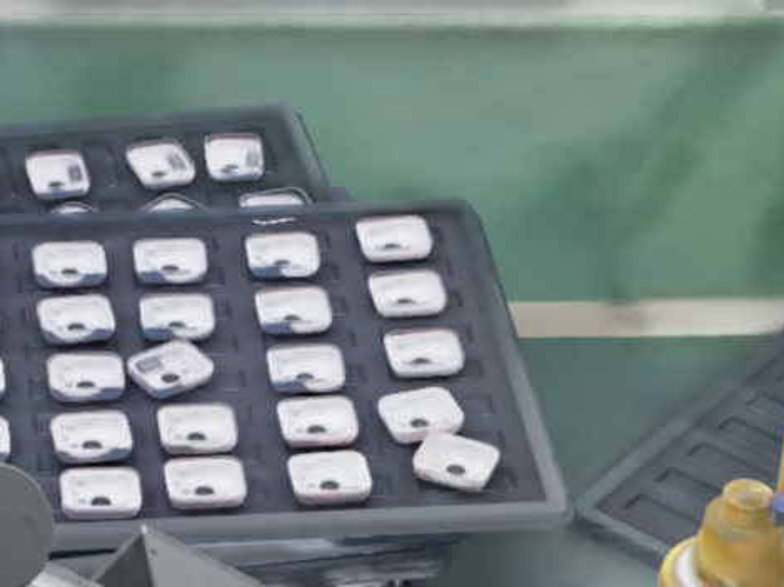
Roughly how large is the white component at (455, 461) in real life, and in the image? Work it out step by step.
Actual span ≈ 4.4 cm
Edges: (417, 451), (492, 471)
Span in pixels = √((492 - 417)² + (471 - 451)²) = 78 px
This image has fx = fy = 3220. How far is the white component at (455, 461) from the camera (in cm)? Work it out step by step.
Depth = focal length · actual span / span in pixels = 3220 · 4.4 / 78 = 181.6 cm
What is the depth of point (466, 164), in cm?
222.6
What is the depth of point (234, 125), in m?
2.079
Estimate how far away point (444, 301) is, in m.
1.889
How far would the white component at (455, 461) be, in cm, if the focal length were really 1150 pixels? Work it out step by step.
Depth = focal length · actual span / span in pixels = 1150 · 4.4 / 78 = 64.9 cm
